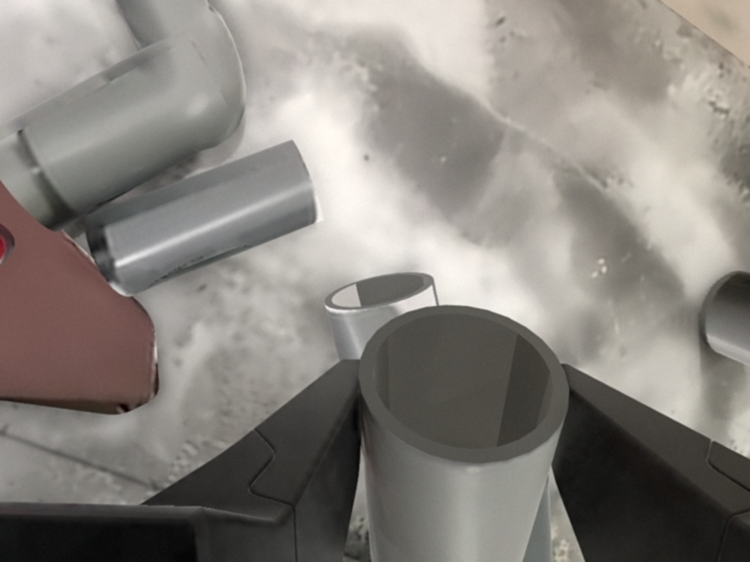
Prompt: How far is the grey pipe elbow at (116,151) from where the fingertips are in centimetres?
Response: The fingertips are 9.5cm from the grey pipe elbow at (116,151).

